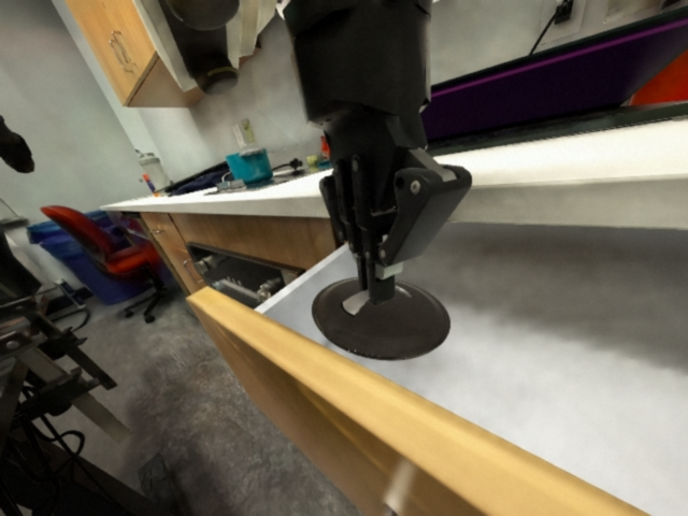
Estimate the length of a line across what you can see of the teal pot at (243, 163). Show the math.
Physical size: about 10.5 cm
Edges: (232, 172), (269, 161)
Size in the image = sqrt((269 - 232)^2 + (172 - 161)^2) = 39 px
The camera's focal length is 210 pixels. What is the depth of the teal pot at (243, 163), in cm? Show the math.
Depth = focal length * physical size / size in the image = 210 * 10.5 / 39 = 56.5 cm
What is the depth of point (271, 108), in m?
1.046
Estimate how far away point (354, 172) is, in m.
0.126
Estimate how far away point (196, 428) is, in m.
0.911
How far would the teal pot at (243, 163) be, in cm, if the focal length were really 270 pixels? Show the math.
Depth = focal length * physical size / size in the image = 270 * 10.5 / 39 = 72.7 cm
